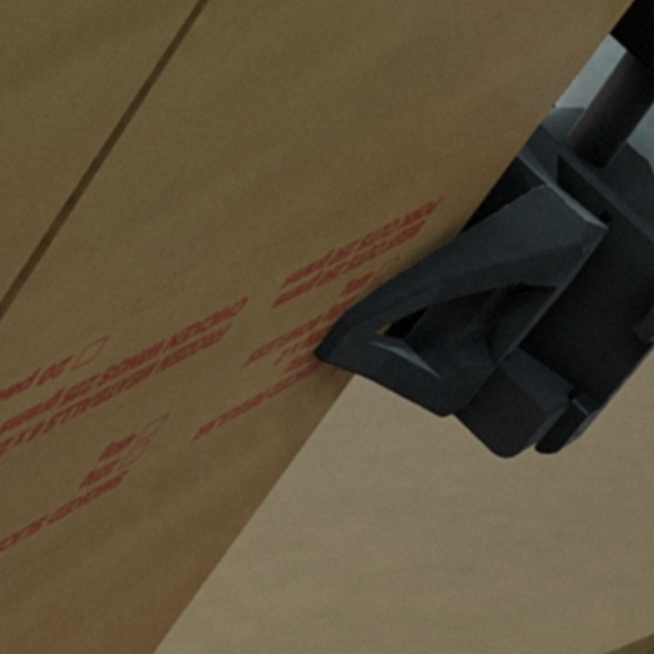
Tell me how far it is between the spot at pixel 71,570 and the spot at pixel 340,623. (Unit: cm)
About 84.1 cm apart.
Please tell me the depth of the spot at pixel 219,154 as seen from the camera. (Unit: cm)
55.7 cm from the camera.
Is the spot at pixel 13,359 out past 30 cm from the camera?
yes
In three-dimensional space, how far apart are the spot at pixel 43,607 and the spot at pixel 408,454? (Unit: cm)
It's about 107.4 cm.
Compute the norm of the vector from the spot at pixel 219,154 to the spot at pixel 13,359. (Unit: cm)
Close to 5.3 cm.
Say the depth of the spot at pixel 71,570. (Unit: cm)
About 71.1 cm.
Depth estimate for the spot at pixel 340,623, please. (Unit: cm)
The depth is 154.4 cm.
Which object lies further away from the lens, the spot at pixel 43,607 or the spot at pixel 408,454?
The spot at pixel 408,454.
